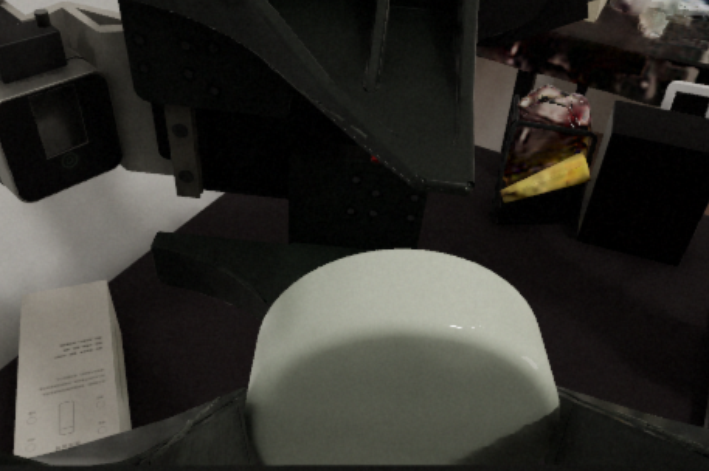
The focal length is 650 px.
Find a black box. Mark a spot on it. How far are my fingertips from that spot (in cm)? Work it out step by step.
Where the fingertips would meet: pixel (398, 380), depth ≈ 13.4 cm
Black box: pixel (667, 152), depth ≈ 63.3 cm
Ahead = object depth - fingertip depth = 63.3 - 13.4 = 49.9 cm
Right of the fingertips ≈ 28.2 cm
Down from the fingertips ≈ -13.1 cm
Straight-line distance = sqrt(ahead^2 + right^2 + down^2) = sqrt(49.9^2 + 28.2^2 + (-13.1)^2) = 58.8 cm
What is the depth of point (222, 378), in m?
0.552
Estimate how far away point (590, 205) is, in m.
0.696
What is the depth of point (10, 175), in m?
0.217
